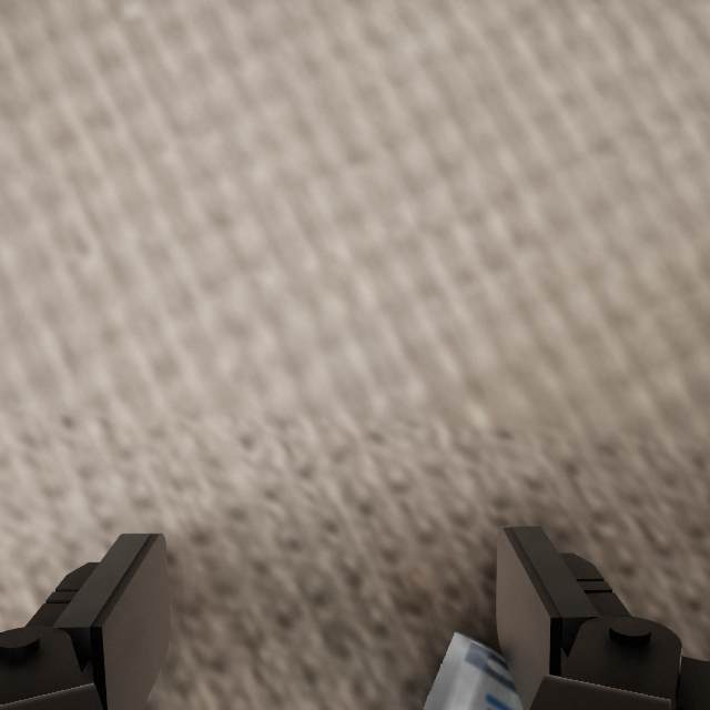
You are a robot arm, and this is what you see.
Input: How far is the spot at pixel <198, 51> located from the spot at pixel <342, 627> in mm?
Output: 124 millimetres.
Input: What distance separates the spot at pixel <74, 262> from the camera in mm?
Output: 176 millimetres.
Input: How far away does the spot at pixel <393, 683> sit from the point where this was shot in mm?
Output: 160 millimetres.
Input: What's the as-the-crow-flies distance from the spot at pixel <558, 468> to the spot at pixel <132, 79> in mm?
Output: 121 millimetres.
